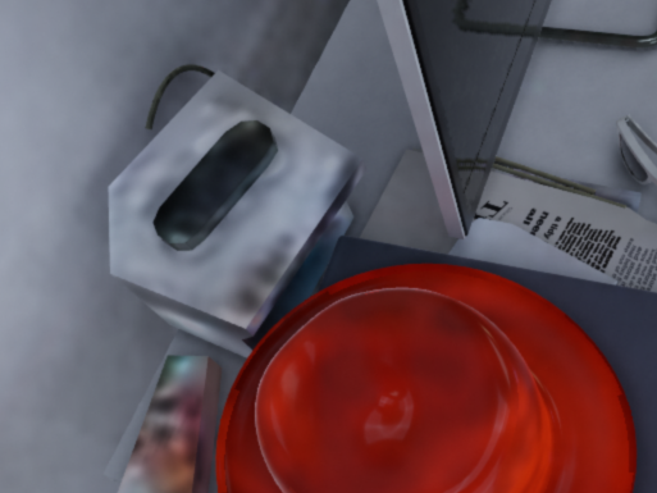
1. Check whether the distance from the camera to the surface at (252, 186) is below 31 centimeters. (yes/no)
No.
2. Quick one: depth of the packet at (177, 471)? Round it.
Approximately 55 centimeters.
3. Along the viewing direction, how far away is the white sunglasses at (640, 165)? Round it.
The white sunglasses at (640, 165) sits about 56 centimeters away.
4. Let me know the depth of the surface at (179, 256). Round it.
The camera is 55 centimeters from the surface at (179, 256).
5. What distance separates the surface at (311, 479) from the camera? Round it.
Depth: 41 centimeters.
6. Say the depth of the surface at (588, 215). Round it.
It's 58 centimeters away.
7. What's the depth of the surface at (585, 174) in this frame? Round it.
It's 60 centimeters away.
